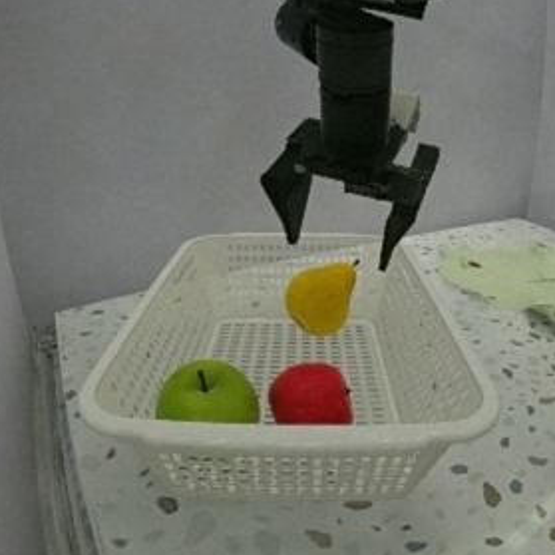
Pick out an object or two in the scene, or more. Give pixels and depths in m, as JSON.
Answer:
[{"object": "yellow pear", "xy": [327, 311], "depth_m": 0.449}, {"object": "white plastic basket", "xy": [233, 444], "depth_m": 0.209}]

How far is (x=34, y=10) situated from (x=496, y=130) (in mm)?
941

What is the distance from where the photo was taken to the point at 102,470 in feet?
1.036

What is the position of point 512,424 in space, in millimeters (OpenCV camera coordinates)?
(220, 136, 348)

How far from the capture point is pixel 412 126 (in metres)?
0.399

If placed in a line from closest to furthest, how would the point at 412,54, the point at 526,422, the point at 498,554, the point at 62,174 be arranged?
the point at 498,554
the point at 526,422
the point at 62,174
the point at 412,54

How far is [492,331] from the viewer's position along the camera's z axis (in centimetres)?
50.7

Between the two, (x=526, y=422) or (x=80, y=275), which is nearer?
(x=526, y=422)

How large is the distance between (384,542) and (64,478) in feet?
0.936

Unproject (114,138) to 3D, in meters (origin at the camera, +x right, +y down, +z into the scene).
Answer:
(-0.227, -0.194, 0.554)

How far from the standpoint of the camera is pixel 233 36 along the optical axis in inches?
22.54

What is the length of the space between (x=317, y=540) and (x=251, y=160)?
1.789 feet

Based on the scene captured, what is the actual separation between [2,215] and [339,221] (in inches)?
21.90

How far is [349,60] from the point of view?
274mm

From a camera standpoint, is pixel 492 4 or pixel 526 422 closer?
pixel 526 422

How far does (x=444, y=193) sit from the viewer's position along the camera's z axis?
878 millimetres

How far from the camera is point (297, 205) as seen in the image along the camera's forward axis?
400 millimetres

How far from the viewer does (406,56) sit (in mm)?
712
